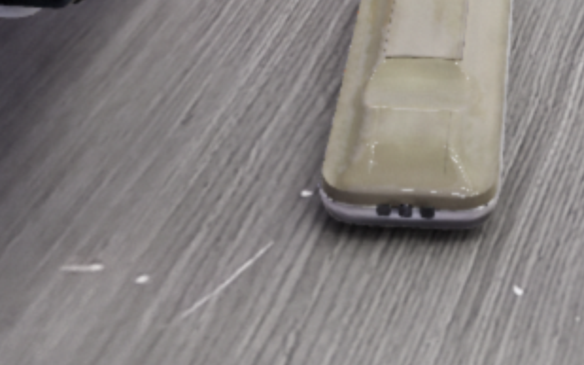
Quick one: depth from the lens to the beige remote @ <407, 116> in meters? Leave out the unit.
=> 0.408
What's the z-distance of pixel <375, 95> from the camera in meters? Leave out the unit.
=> 0.422
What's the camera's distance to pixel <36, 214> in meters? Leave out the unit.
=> 0.420
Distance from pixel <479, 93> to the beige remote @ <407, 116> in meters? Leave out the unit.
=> 0.029
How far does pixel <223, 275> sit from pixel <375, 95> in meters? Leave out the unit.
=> 0.072
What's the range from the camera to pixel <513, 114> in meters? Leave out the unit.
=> 0.444
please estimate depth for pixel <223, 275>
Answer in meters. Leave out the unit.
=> 0.394
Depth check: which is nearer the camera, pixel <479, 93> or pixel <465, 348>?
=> pixel <465, 348>
